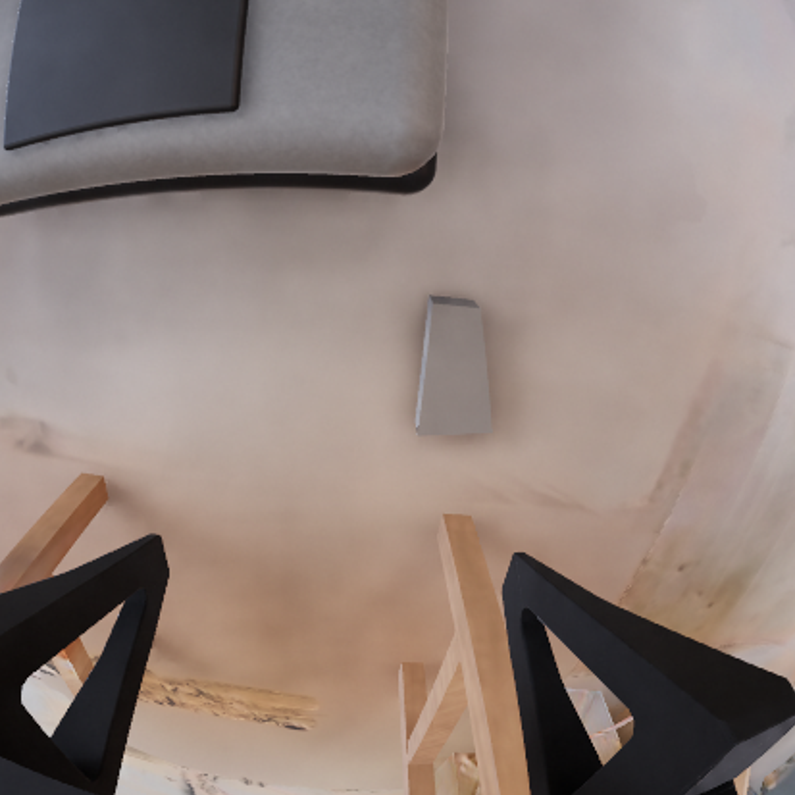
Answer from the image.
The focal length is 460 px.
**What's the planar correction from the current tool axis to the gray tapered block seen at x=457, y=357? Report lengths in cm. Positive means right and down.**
(11.1, 4.8)

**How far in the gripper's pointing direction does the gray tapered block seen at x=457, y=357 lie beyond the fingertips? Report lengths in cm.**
37.0

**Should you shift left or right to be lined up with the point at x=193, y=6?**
left

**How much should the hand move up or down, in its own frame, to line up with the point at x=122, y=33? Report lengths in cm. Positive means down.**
-24.0

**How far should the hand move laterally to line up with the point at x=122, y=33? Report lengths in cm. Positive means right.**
-15.7

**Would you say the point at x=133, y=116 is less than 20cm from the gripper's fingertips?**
no

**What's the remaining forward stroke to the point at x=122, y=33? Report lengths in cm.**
20.9

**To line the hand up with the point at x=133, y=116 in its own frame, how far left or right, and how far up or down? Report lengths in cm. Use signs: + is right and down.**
(-14.5, -17.1)

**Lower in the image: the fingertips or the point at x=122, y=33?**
the fingertips

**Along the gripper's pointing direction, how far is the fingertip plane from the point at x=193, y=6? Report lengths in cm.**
20.8

